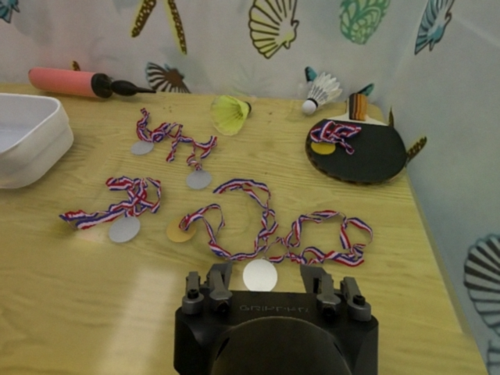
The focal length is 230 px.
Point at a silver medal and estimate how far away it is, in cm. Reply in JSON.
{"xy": [141, 149], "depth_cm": 40.7}
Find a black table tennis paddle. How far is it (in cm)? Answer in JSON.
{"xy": [365, 166], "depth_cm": 35.9}
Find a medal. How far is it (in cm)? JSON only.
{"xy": [195, 216], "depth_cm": 29.0}
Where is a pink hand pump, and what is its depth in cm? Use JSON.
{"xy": [84, 82], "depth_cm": 48.7}
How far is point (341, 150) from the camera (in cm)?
38.2
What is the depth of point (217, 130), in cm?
43.5
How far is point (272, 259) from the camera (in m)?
0.27
